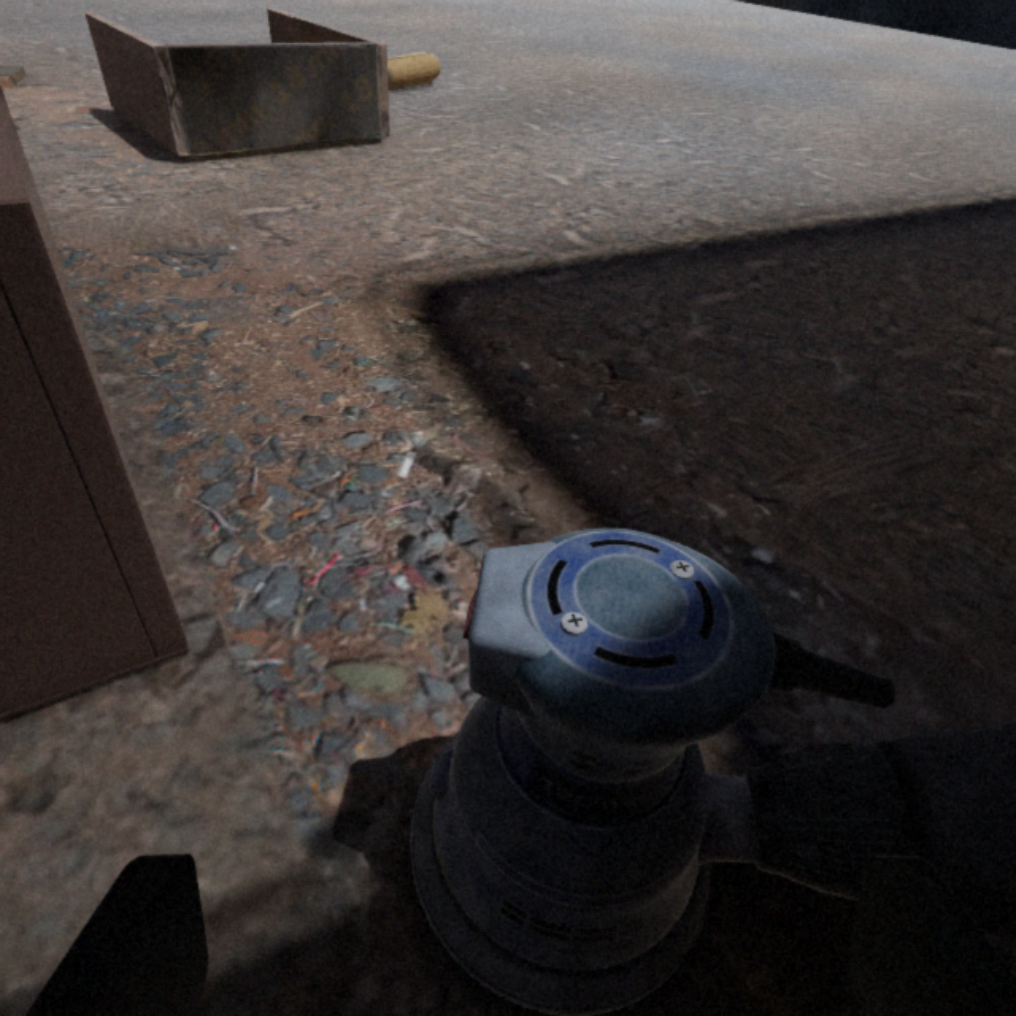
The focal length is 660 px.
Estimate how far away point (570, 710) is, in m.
0.162
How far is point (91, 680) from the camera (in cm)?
30.7
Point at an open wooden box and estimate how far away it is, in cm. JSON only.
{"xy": [180, 103], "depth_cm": 88.3}
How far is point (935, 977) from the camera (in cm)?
7.1
